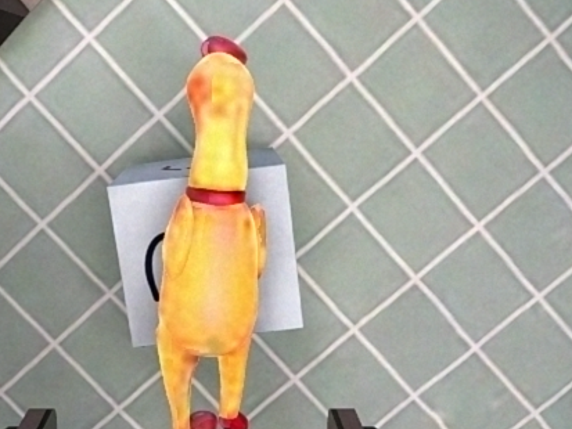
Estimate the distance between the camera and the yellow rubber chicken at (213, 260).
9.8 inches

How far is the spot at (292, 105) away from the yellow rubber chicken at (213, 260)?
4.8 inches

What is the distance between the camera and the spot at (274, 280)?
11.3 inches

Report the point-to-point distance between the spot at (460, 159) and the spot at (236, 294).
6.0 inches

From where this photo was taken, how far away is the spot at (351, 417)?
7.7 inches

